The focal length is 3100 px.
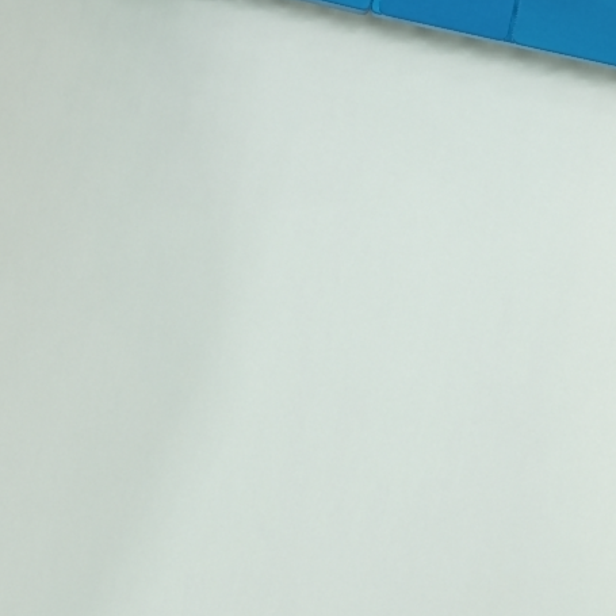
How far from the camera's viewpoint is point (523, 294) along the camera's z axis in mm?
958

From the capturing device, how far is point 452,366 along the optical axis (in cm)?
95.7

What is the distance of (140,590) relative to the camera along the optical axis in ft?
3.13

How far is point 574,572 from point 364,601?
6.5 centimetres

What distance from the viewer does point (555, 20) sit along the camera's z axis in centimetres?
94.5

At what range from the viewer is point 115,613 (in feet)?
3.13

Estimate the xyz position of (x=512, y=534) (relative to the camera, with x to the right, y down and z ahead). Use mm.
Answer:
(63, 70, 958)

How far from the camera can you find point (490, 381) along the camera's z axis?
0.96 m

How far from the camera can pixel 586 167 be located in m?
0.96

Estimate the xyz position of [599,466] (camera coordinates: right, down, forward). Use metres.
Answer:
(0.090, 0.049, 0.958)

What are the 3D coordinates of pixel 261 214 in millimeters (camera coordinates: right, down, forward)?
(-14, -29, 955)

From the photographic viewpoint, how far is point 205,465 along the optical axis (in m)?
0.95

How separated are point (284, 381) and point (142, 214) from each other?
0.221 ft

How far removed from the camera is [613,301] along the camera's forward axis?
3.144ft

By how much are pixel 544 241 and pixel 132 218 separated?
0.419ft

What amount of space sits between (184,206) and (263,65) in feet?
0.16
